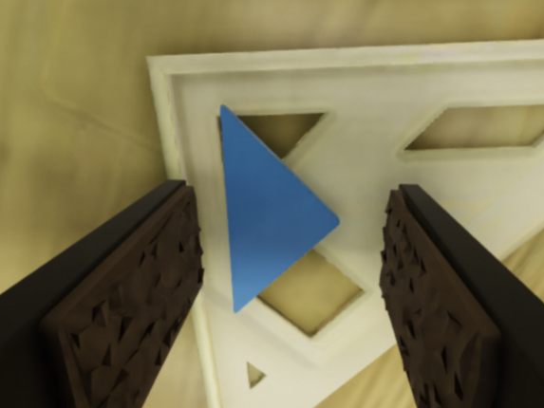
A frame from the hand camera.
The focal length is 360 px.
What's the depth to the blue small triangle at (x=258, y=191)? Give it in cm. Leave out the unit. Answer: 9.1
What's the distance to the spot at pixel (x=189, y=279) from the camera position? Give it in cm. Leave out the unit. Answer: 7.7
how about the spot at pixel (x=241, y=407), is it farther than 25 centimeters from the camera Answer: nope
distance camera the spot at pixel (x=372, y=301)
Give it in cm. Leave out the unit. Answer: 10.3
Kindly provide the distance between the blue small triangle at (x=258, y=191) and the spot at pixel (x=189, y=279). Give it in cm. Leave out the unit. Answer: 2.7
